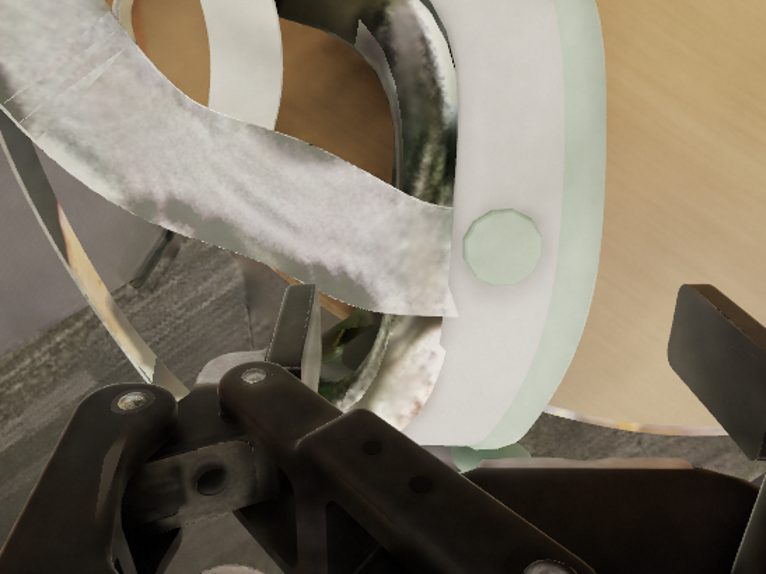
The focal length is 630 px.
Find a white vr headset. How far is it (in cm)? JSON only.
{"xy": [62, 65], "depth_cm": 16.3}
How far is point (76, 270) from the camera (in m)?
0.244
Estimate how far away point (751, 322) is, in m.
0.127
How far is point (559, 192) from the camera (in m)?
0.199
